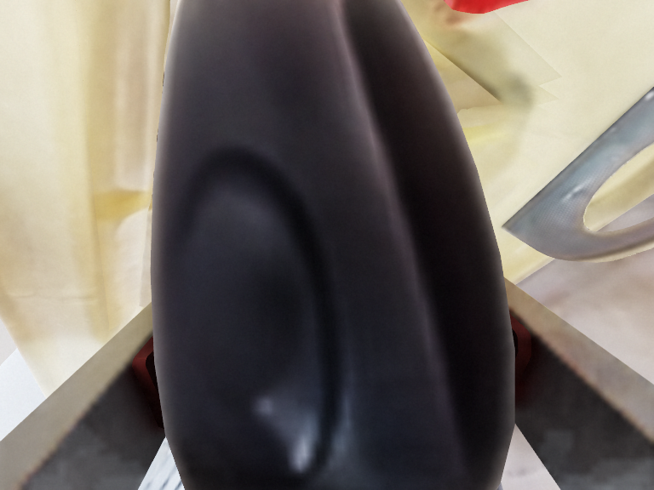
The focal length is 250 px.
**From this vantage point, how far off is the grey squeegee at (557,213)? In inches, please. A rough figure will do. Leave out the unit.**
8

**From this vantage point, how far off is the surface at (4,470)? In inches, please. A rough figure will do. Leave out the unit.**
1

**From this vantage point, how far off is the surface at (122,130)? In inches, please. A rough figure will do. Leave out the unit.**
8

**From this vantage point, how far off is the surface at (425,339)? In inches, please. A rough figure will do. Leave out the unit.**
1

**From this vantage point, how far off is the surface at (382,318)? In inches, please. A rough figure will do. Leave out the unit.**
1

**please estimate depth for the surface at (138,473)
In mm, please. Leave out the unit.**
35

